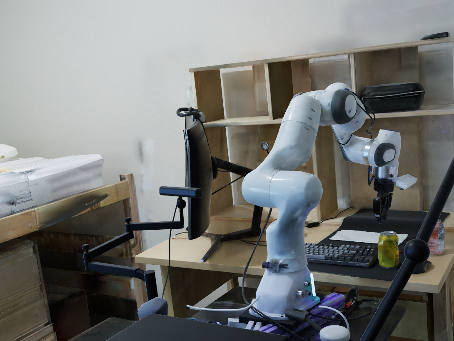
<question>Give the 3D distance separating the white paper near (365,235) and the yellow soda can near (390,261). Tell me briefly.</question>
<answer>~40 cm</answer>
<question>I'm about to grab the yellow soda can near (390,261). How wide is it? Tell me briefly.</question>
<answer>About 7 cm across.</answer>
<question>How long does the yellow soda can near (390,261) measure from end to end? Tell me briefly.</question>
<answer>Around 13 cm, longest side.</answer>
